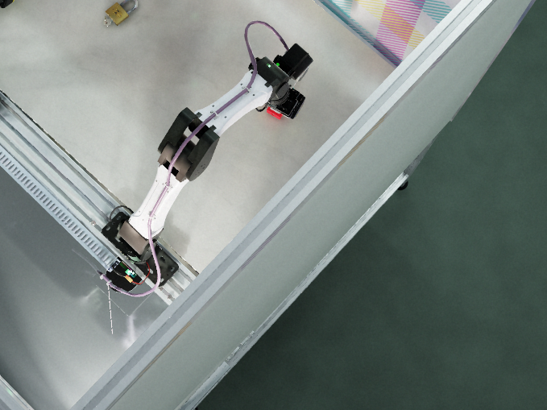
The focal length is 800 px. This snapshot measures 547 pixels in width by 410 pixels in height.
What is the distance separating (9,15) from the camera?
2.021 meters

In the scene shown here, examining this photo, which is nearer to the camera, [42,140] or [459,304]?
[42,140]

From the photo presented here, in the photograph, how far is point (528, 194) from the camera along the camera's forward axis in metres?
2.709

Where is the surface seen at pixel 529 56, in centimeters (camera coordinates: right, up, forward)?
(89.9, 52.0, 282.0)

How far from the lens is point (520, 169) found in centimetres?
272.9

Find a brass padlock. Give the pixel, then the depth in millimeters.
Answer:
[120, 13], 2005 millimeters

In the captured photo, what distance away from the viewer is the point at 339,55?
200.2cm

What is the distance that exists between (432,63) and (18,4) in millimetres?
1369

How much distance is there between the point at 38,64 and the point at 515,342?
1.700m

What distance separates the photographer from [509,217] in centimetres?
269.2

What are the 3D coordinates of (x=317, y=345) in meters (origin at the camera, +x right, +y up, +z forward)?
(0.143, -0.454, 2.592)

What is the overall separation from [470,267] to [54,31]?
150.7cm

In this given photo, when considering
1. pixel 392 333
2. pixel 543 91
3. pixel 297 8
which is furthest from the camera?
pixel 543 91

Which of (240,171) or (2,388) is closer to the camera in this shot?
(2,388)

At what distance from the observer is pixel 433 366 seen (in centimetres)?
258.0

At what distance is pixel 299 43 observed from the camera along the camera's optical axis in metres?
2.009

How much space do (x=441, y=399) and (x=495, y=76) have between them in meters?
1.119

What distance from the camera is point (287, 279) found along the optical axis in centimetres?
153.3
